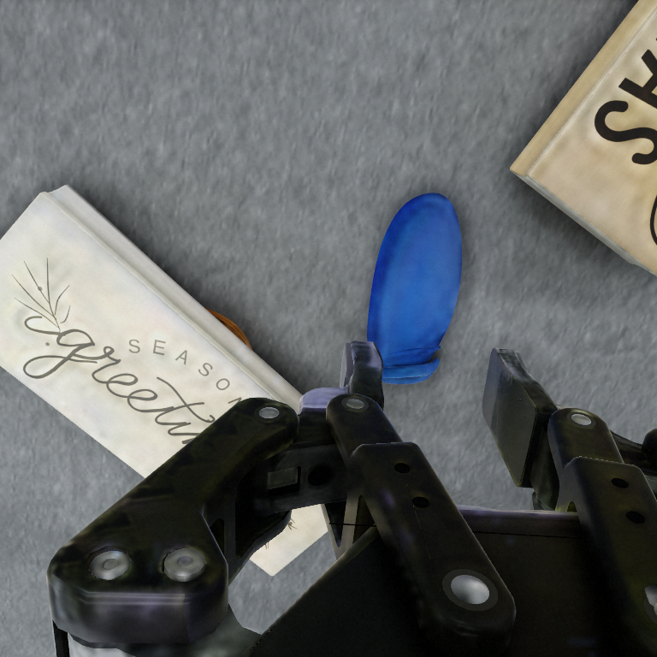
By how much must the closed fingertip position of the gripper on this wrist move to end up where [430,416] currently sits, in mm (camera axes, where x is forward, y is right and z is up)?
(40, 7, -18)

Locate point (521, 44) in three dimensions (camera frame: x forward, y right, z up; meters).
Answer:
(0.175, 0.057, 0.084)

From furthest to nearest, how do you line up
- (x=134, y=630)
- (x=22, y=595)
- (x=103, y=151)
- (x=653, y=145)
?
1. (x=22, y=595)
2. (x=103, y=151)
3. (x=653, y=145)
4. (x=134, y=630)

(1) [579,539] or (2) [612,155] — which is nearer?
(1) [579,539]

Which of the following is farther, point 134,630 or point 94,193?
point 94,193

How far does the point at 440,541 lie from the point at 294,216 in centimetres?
12.8

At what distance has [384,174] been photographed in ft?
0.612

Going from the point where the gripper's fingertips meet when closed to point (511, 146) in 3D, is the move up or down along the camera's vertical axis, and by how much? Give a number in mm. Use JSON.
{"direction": "up", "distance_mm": 70}

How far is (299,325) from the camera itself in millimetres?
202

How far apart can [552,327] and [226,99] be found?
5.09 inches

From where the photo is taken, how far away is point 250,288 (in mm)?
198

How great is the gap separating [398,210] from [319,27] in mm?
58

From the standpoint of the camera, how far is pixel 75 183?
186mm

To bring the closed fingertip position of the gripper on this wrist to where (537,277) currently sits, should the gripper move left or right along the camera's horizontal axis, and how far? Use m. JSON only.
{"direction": "right", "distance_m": 0.040}

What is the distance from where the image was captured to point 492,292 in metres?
0.200

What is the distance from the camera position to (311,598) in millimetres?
81

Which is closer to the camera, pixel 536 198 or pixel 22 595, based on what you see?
pixel 536 198

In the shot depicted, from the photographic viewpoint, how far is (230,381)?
18.1 centimetres

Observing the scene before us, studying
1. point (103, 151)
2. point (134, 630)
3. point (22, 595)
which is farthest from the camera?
point (22, 595)

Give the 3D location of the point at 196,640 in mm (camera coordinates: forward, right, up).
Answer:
(80, -18, -42)

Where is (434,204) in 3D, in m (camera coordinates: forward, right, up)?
(0.186, 0.033, 0.039)

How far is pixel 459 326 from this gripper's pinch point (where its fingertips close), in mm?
35

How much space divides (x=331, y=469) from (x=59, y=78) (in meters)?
0.140

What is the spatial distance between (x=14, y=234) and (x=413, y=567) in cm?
14.2

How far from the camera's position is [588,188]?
16.3 centimetres

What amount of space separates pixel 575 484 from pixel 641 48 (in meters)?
0.115

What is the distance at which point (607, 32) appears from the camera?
17.4 centimetres
